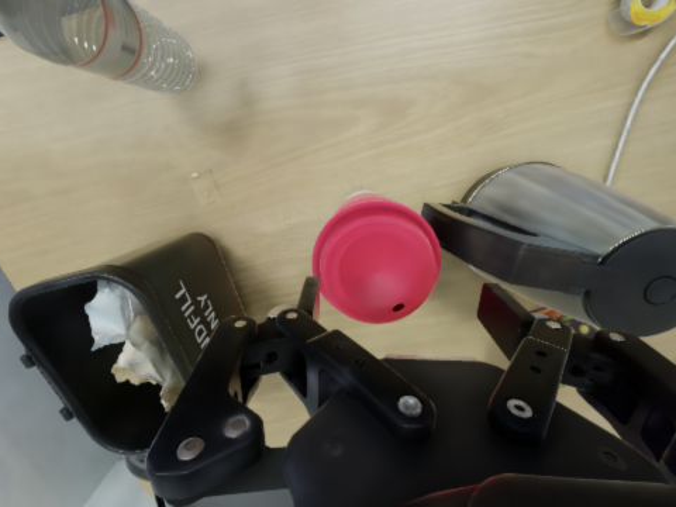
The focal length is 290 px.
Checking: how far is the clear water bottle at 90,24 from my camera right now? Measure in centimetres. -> 18.9
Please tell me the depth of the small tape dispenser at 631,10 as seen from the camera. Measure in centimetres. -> 27.5
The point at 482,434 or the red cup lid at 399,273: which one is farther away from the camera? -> red cup lid at 399,273
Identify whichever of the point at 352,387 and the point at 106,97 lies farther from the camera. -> point at 106,97
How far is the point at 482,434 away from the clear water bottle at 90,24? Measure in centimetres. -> 29.5
